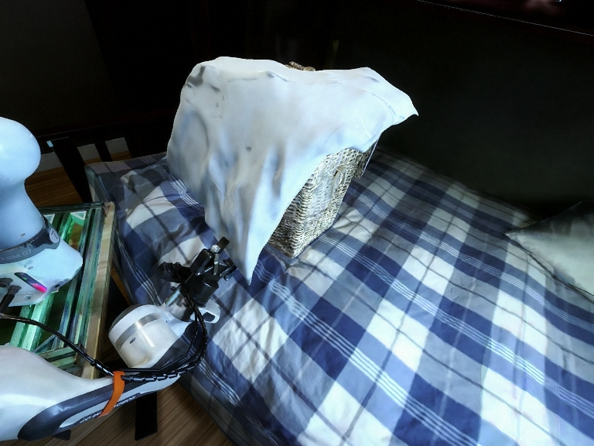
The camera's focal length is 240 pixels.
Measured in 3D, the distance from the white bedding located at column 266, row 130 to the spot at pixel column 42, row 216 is 52.4 cm.
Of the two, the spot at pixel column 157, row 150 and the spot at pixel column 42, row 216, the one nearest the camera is the spot at pixel column 42, row 216.
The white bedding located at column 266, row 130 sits 47.9 cm from the camera.
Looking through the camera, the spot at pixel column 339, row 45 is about 174.1 cm away.
